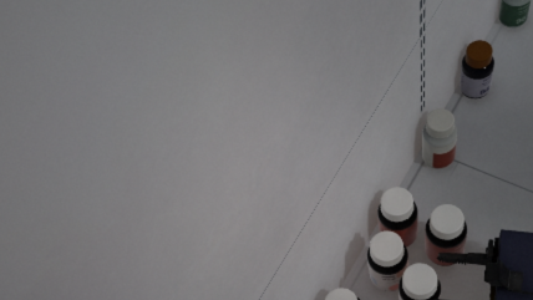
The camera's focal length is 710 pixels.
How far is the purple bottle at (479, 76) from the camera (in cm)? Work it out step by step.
True size ~ 4.9 cm
Endpoints: (460, 76), (491, 77)
Size in pixels = sqrt((491 - 460)**2 + (77 - 76)**2) = 31 px
Distance = focal length * true size / size in pixels = 710 * 4.9 / 31 = 112.2 cm
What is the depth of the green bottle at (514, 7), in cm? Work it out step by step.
True size ~ 5.0 cm
Endpoints: (499, 6), (529, 9)
Size in pixels = sqrt((529 - 499)**2 + (9 - 6)**2) = 30 px
Distance = focal length * true size / size in pixels = 710 * 5.0 / 30 = 118.3 cm
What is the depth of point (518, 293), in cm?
89.5
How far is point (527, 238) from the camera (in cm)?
92.4
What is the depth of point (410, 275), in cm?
95.8
